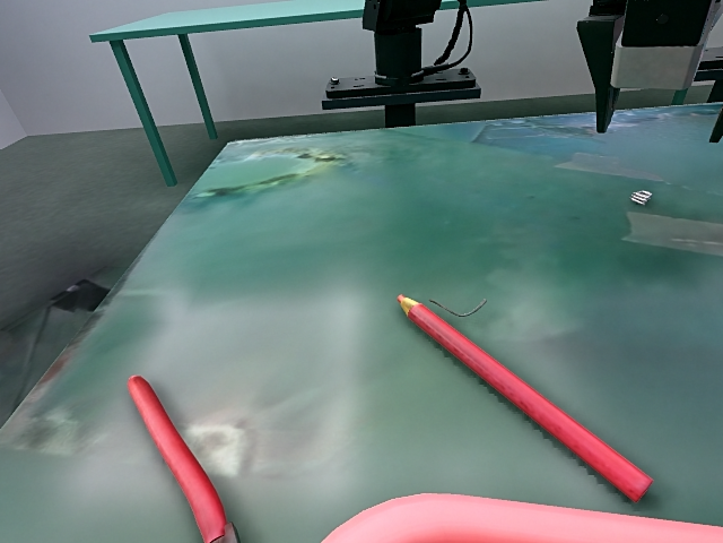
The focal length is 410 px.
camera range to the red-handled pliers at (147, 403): 193 millimetres
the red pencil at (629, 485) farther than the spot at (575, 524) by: 65 millimetres
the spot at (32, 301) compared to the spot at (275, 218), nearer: the spot at (275, 218)
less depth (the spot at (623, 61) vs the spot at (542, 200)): the spot at (623, 61)
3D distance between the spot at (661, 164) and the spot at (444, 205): 199 millimetres
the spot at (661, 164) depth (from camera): 358 millimetres
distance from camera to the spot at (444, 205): 333 millimetres
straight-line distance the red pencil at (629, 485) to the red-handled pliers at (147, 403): 203 millimetres
